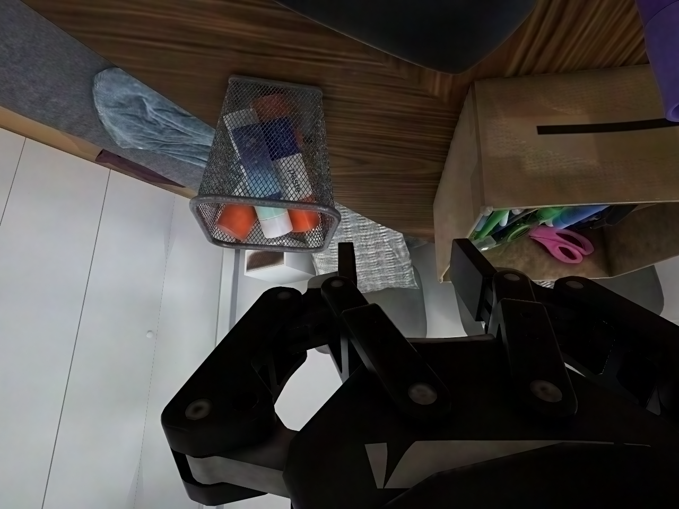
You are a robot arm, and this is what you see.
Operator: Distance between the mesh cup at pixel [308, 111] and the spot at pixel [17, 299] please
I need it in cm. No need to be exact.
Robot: 188 cm.
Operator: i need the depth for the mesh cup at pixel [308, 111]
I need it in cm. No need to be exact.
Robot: 29 cm.
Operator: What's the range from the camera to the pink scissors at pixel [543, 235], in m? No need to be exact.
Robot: 0.43 m.
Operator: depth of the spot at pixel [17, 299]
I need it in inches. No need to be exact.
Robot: 60 in.
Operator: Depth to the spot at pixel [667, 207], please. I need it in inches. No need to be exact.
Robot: 13 in.
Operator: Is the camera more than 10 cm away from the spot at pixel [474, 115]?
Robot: Yes.
